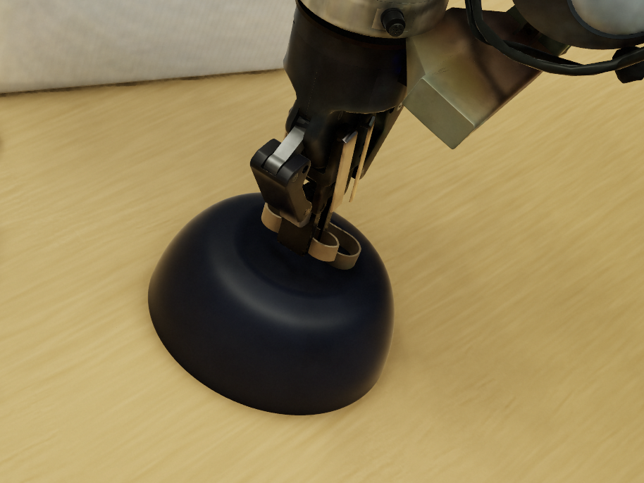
The spot at pixel (25, 22) lies at a distance from the rubber band @ (320, 248) of about 29.0 centimeters.
Behind the spot at pixel (299, 421), at a greater camera distance, sits the spot at pixel (518, 137), by 31.3 centimeters.
The range from the camera to the black bowl @ (230, 293) is 90.7 centimeters.
Out of the spot at pixel (204, 111) and the rubber band @ (320, 248), closest to the camera is the rubber band @ (320, 248).
Relative to the camera, the spot at pixel (25, 22) sits at a depth of 102.2 centimeters.
The straight-line distance between the spot at pixel (299, 421) and the black bowl @ (230, 293) is 9.5 centimeters.
Measured from the camera, the spot at pixel (337, 127) is 83.8 centimeters away.
Along the camera's viewing axis, the spot at pixel (138, 109) is 110.6 centimeters out.
